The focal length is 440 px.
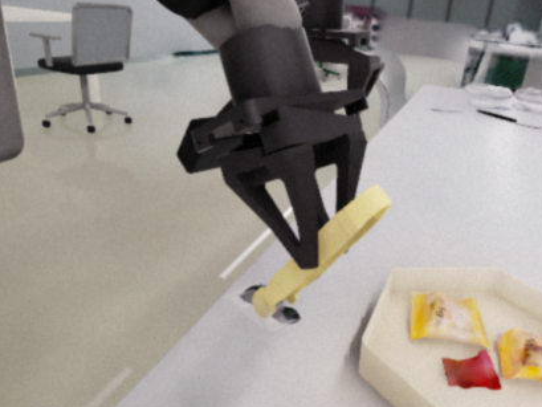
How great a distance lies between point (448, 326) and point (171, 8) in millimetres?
331

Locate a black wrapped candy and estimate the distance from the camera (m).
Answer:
(263, 312), 0.319 m

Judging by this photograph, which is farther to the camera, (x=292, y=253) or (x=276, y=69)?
(x=292, y=253)

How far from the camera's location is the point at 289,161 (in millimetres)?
235

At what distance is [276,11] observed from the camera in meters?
0.250

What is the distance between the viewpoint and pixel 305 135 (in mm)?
244

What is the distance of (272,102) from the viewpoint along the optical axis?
0.766ft

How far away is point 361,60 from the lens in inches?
15.01

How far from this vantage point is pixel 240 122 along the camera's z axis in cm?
23.3

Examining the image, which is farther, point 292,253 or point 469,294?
point 469,294

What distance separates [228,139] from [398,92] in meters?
1.352

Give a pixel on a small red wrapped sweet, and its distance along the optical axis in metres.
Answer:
[465,370], 0.340 metres

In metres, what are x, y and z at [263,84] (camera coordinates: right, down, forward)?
(-0.004, -0.069, 0.254)

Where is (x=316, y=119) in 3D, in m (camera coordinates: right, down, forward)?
(0.027, -0.049, 0.254)

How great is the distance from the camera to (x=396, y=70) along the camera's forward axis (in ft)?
4.952

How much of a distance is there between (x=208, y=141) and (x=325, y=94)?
7.5 cm

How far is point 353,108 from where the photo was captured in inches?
11.54

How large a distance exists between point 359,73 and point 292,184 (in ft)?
0.622

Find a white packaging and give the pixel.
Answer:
(484,88)

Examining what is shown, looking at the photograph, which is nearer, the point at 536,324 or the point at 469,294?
the point at 536,324
